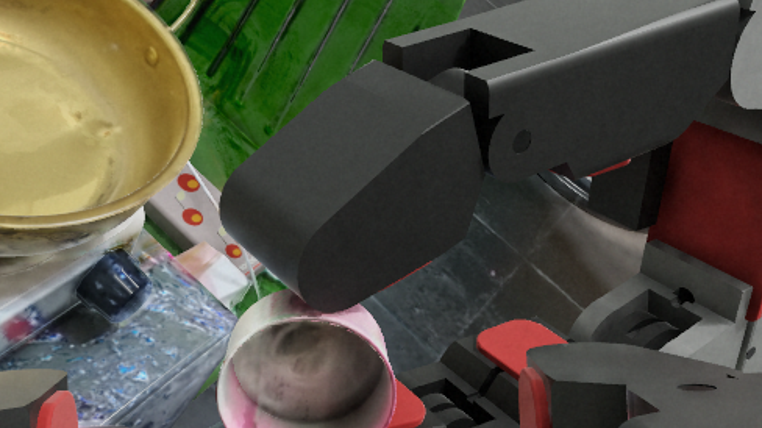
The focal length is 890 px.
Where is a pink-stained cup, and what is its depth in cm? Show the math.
Position in the image: (309, 399)
Opposite edges: (222, 365), (396, 401)
Span in the image = sqrt((396 - 222)^2 + (401 - 365)^2) = 178 px
True span: about 4.4 cm
Distance from the camera = focal length * true span / span in the image = 890 * 4.4 / 178 = 22.0 cm
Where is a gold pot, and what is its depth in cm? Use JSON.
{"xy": [22, 141], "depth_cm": 44.8}
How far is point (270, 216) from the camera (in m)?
0.201
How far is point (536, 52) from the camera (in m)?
0.213
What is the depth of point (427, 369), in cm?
28.9
